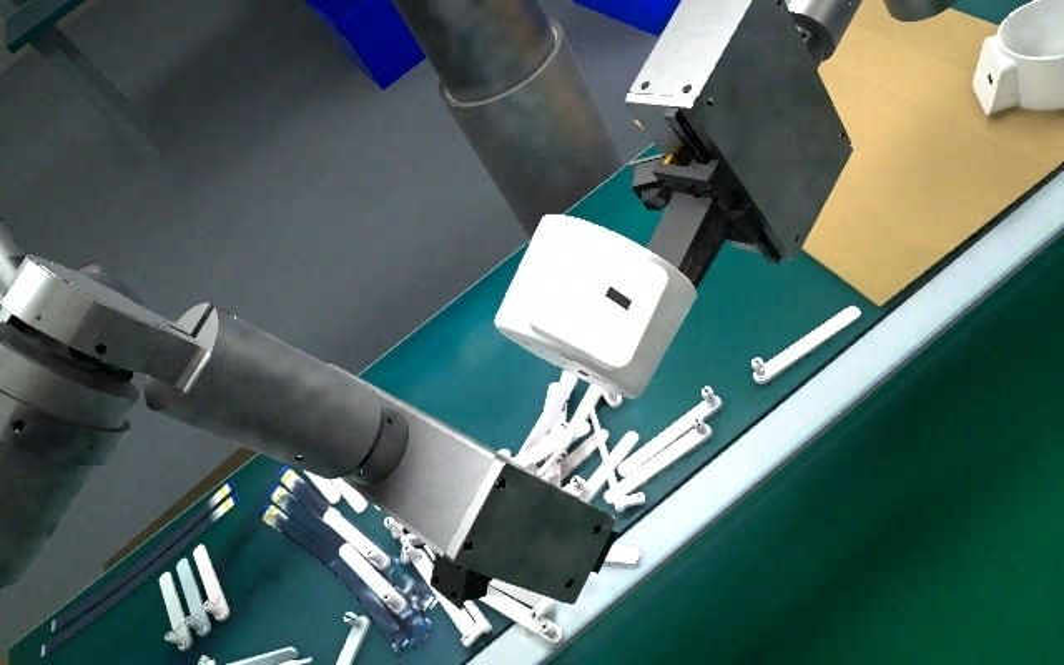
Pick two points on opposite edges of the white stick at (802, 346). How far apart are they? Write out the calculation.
True size ≈ 10.1 cm
Edge pixels: (753, 374), (860, 315)
Apparent size = √((860 − 753)² + (374 − 315)²) = 122 px
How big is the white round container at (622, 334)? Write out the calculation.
True size ≈ 8.3 cm
Edge pixels: (519, 266), (671, 342)
Apparent size = √((671 − 519)² + (342 − 266)²) = 170 px
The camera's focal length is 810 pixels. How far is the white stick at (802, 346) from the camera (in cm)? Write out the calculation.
Distance = focal length × true size ÷ apparent size = 810 × 10.1 ÷ 122 = 67.1 cm
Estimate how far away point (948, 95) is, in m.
0.77
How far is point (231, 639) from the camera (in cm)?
75.2
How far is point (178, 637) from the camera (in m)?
0.76
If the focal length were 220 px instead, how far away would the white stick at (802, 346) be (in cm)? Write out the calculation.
Distance = focal length × true size ÷ apparent size = 220 × 10.1 ÷ 122 = 18.2 cm
